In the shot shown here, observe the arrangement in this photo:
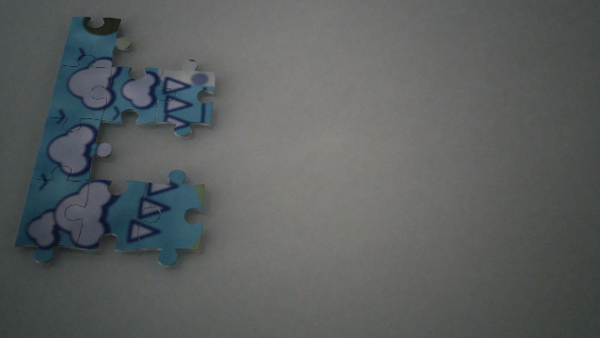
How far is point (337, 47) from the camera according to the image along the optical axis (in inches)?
9.67

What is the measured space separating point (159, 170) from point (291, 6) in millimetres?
75

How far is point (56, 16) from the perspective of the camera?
24.7cm

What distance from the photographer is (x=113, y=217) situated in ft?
0.660

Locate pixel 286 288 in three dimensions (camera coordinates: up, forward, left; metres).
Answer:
(-0.029, 0.194, 0.003)

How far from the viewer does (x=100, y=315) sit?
0.615ft

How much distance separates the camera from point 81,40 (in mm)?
238

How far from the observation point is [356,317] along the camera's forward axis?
0.626ft

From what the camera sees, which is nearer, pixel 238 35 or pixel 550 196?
pixel 550 196

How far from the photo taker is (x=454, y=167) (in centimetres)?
22.0

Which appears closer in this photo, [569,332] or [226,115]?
[569,332]

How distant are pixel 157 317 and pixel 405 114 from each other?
0.091 metres

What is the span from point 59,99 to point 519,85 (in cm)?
13.3

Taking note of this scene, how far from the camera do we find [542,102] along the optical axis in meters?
0.236

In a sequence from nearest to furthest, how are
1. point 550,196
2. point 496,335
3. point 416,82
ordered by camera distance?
point 496,335 < point 550,196 < point 416,82

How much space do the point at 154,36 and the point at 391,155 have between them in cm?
8.1

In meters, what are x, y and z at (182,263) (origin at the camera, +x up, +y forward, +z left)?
(-0.023, 0.197, 0.029)

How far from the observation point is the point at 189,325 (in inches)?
7.37

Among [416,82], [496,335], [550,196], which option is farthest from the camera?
[416,82]

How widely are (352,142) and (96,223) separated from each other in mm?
72

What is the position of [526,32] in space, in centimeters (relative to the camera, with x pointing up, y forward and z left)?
(4.3, 25.4, -7.1)

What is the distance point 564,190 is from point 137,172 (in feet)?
0.374
